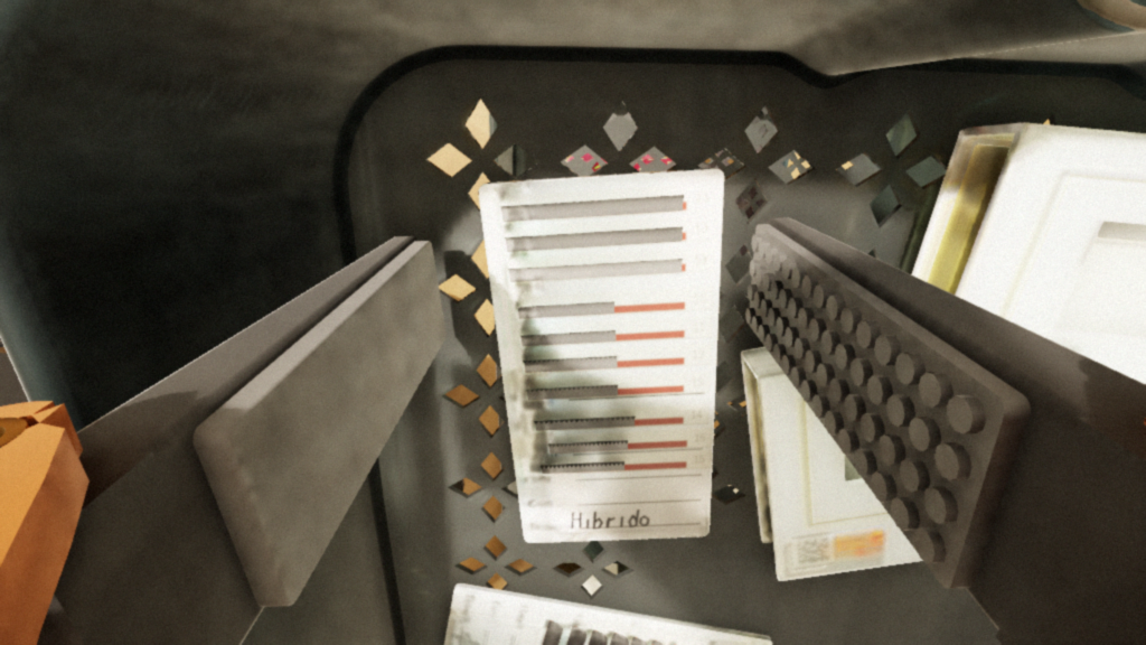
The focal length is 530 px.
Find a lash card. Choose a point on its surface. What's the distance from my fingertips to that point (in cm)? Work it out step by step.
Where the fingertips would meet: at (591, 273), depth ≈ 10.8 cm
Lash card: at (626, 440), depth ≈ 13.1 cm
Ahead = object depth − fingertip depth = 13.1 − 10.8 = 2.3 cm
Right of the fingertips ≈ 1.0 cm
Down from the fingertips ≈ 3.9 cm
Distance = √(ahead² + right² + down²) = √(2.3² + 1.0² + 3.9²) = 4.6 cm
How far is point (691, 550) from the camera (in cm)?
15.0
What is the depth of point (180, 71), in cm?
6.1
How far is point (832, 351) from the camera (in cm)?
6.7
